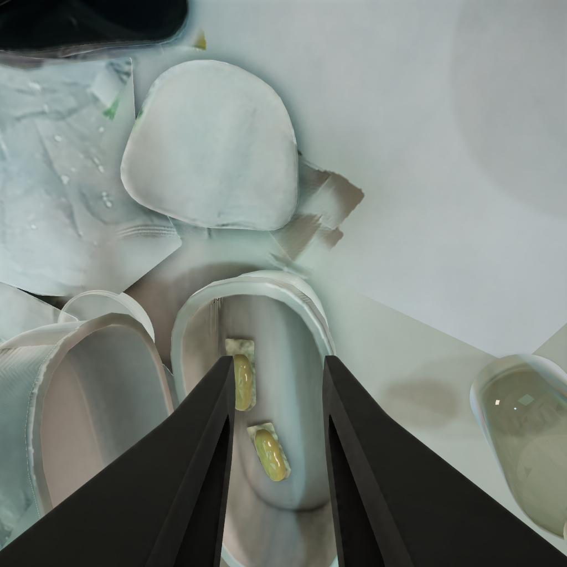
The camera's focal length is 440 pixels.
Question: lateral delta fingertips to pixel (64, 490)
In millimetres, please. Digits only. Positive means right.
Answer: -83

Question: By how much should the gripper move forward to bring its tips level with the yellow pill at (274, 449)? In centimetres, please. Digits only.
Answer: 5.5

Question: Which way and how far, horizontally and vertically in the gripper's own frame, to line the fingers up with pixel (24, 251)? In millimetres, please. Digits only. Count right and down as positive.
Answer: (-122, 16)

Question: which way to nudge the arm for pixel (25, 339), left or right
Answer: left

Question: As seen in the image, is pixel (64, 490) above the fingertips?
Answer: no

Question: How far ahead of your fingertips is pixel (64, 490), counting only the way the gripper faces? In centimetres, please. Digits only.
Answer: 1.6

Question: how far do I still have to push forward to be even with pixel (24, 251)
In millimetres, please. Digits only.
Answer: 102

